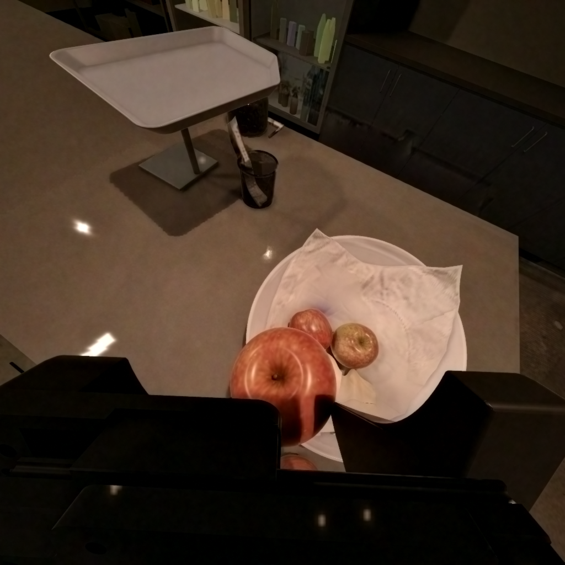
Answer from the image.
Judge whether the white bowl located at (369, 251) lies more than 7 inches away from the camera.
Yes.
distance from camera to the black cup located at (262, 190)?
18.8 inches.
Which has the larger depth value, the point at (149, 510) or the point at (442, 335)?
The point at (442, 335).
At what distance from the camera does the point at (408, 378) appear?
12.0 inches.
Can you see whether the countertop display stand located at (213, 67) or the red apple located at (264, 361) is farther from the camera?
The countertop display stand.
